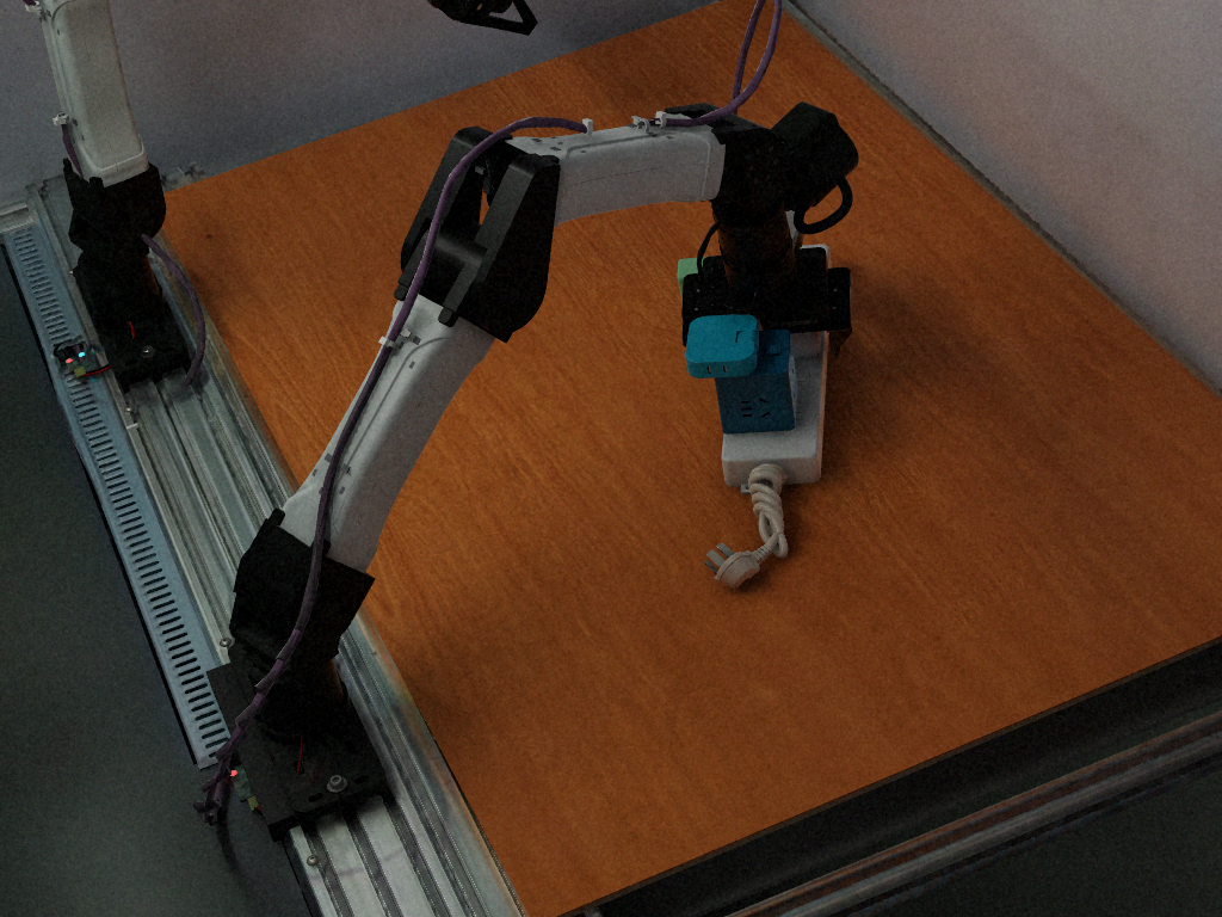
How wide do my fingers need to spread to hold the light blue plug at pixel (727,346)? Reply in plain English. roughly 0.06 m
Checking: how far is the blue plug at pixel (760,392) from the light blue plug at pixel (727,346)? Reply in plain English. approx 0.05 m
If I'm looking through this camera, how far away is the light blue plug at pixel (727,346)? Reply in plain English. About 1.96 m.
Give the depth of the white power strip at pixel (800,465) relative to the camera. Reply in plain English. About 1.96 m.
